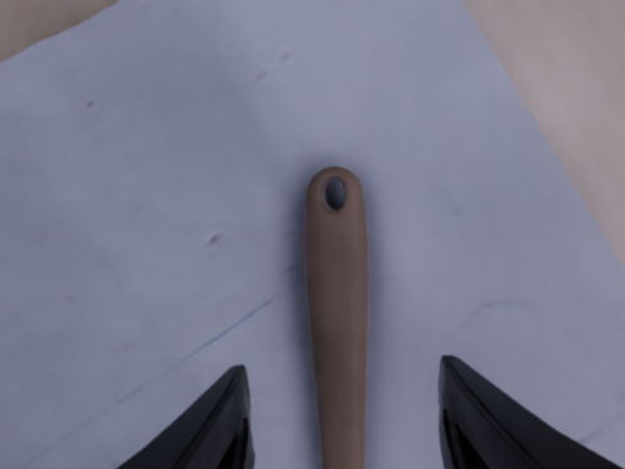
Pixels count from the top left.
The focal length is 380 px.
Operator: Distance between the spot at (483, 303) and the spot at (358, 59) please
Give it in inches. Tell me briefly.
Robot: Somewhere around 4 inches.
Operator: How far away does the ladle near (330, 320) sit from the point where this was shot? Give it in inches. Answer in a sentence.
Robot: That's 5 inches.
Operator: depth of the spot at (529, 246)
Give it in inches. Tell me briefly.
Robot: Close to 6 inches.
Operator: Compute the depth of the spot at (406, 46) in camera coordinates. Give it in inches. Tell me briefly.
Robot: Approximately 6 inches.
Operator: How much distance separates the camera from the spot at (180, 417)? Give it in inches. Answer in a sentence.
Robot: It's about 3 inches away.
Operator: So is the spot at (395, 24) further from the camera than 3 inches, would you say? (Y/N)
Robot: Y
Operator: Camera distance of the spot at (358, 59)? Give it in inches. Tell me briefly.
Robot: 6 inches or so.
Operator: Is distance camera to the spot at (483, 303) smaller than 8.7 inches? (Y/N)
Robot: Y
